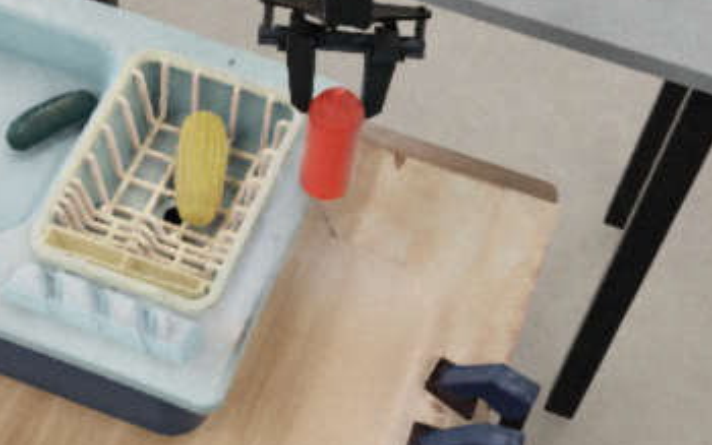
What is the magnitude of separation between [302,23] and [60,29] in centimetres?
23.2

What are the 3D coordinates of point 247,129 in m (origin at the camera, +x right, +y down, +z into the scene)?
(-0.077, -0.066, 1.084)

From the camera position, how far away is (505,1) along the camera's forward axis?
4.104ft

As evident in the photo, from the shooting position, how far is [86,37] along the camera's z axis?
1062mm

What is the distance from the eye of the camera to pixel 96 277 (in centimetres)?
94.7

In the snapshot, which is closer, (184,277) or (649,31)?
(184,277)

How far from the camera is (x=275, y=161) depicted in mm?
1006

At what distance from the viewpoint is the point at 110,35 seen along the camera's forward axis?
105.9cm

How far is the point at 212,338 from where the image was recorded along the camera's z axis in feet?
3.07

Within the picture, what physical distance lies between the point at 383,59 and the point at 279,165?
0.12 meters

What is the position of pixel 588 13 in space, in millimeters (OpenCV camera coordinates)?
(187, -168, 1252)

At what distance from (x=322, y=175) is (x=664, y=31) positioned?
0.41 m

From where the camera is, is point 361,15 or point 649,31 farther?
point 649,31

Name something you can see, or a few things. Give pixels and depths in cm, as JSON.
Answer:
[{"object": "yellow corn cob", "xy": [194, 206], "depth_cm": 101.2}, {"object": "red ketchup bottle", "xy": [320, 153], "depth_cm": 94.7}, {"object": "dark green cucumber", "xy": [70, 106], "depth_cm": 106.0}, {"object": "yellow dish rack", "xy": [90, 261], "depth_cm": 95.1}]

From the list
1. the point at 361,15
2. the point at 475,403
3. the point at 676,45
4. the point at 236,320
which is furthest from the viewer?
the point at 676,45

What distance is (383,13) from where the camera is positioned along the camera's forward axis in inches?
36.13

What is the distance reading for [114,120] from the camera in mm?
1028

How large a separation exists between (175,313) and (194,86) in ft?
0.60
